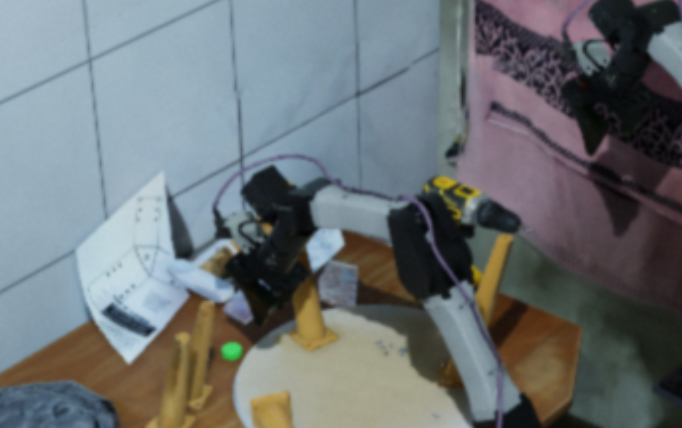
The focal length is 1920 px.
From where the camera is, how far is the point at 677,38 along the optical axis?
2.873m

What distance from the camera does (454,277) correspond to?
8.800 ft

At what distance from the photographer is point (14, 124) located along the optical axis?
9.856ft

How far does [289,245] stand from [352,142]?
822mm

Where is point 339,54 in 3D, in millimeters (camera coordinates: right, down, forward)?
(-4, -296, 3580)

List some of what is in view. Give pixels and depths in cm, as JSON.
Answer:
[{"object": "leaning paper sheet", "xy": [126, 269], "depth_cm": 326.4}]

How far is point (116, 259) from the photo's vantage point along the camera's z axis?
3.251m

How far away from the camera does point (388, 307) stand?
3.228 m

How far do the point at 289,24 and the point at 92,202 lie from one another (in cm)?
51.3

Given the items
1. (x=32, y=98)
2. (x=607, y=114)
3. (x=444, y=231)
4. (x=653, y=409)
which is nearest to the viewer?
(x=444, y=231)

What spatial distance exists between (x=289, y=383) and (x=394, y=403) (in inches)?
6.94

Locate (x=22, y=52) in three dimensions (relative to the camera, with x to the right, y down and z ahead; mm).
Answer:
(-491, -248, 2967)

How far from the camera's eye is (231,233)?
2974 mm

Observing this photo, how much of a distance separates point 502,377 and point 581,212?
1.033 meters

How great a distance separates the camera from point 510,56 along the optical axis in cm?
366.4

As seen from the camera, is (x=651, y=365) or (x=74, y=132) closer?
(x=74, y=132)

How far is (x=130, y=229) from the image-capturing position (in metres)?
3.266

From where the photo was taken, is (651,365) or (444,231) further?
(651,365)
